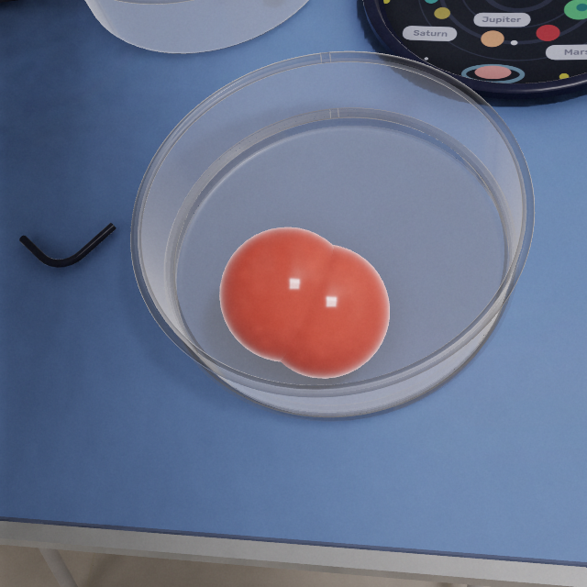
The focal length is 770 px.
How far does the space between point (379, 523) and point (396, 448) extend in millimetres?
23

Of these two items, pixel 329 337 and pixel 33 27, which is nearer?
pixel 329 337

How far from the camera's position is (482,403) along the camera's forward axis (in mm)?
236

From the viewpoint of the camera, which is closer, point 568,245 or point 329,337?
point 329,337

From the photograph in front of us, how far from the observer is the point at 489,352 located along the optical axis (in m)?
0.24

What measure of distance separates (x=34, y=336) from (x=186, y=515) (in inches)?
3.46

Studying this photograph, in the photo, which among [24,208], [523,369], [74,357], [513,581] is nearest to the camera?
[513,581]

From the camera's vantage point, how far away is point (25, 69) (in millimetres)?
337

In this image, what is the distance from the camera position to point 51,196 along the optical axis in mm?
302

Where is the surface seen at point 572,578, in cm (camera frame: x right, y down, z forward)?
(7.6, 7.8, 21.1)

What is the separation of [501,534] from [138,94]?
219mm

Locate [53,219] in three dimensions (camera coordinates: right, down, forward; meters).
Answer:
(-0.092, -0.028, 0.296)

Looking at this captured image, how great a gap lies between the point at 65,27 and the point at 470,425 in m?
0.25

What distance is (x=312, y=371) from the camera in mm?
229

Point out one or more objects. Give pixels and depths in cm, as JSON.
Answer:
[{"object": "red planet ball", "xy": [283, 305], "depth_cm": 21.8}]

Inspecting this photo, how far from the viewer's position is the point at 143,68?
32.5 cm

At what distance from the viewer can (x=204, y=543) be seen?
0.759ft

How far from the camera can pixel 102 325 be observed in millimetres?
271
